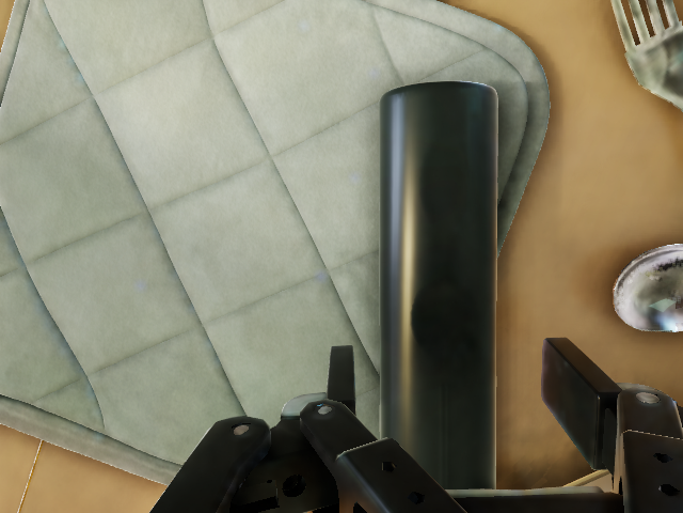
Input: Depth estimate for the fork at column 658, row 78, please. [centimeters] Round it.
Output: 19
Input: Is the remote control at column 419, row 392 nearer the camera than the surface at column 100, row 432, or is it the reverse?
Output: remote control at column 419, row 392
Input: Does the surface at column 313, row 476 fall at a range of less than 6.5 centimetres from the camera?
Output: no
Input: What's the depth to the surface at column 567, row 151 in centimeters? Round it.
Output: 20
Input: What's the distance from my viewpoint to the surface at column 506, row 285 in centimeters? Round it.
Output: 21
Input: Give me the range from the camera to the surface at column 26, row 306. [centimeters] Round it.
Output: 20
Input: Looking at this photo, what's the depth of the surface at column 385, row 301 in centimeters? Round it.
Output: 19
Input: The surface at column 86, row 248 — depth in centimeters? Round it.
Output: 20
